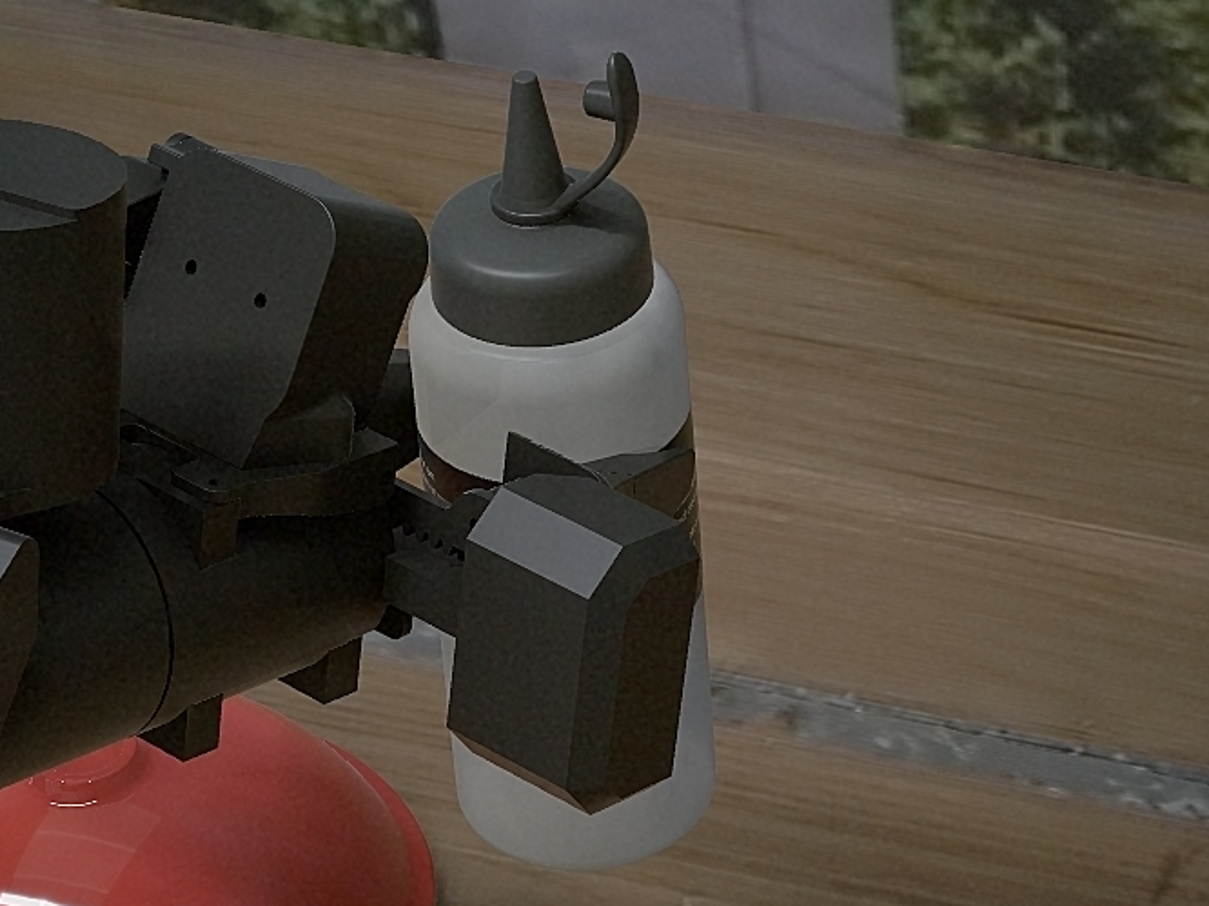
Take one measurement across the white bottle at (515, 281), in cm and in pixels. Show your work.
Actual size ~ 5.5 cm
Endpoints: (414, 302), (651, 253)
Size in the image = sqrt((651 - 414)**2 + (302 - 253)**2) = 242 px
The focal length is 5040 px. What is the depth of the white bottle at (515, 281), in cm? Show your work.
Depth = focal length * actual size / size in the image = 5040 * 5.5 / 242 = 114.5 cm
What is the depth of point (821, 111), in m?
1.548
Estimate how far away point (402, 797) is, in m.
1.302
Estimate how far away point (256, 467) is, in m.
1.017
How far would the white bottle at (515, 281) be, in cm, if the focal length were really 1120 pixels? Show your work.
Depth = focal length * actual size / size in the image = 1120 * 5.5 / 242 = 25.5 cm
